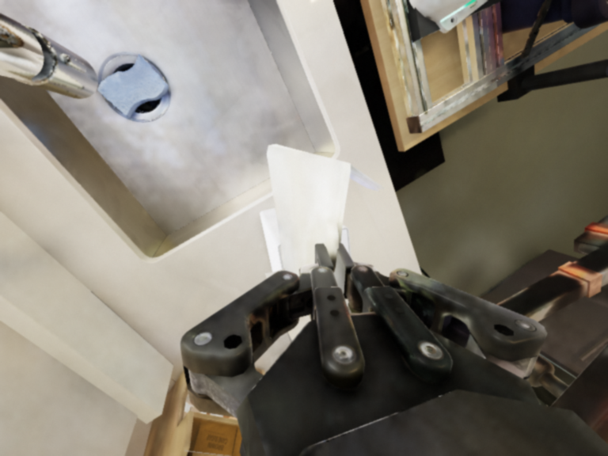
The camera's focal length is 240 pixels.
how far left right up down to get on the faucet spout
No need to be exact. left by 16 cm, up by 12 cm
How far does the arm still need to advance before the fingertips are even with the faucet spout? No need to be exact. around 1 cm
